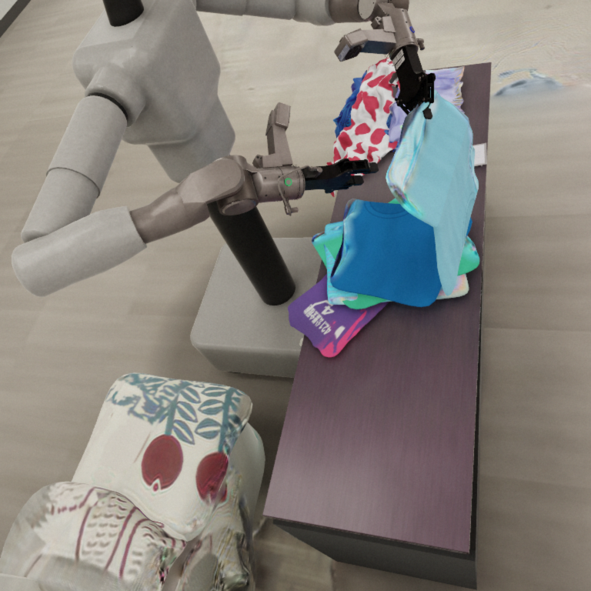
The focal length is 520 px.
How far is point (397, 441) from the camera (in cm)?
104.8
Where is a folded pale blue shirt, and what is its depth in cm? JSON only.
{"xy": [447, 188], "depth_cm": 94.8}
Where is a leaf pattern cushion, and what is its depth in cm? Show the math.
Position in the image: (166, 468)
Opposite edges: (138, 503), (188, 381)
Size in the image = √((188 − 138)² + (503 − 381)²) = 132 px
Real size ≈ 35.4 cm
Depth = focal length × real size / size in the image = 520 × 35.4 / 132 = 139.5 cm
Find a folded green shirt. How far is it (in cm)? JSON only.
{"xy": [334, 240], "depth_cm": 134.1}
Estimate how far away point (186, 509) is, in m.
1.302
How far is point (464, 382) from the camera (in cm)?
107.4
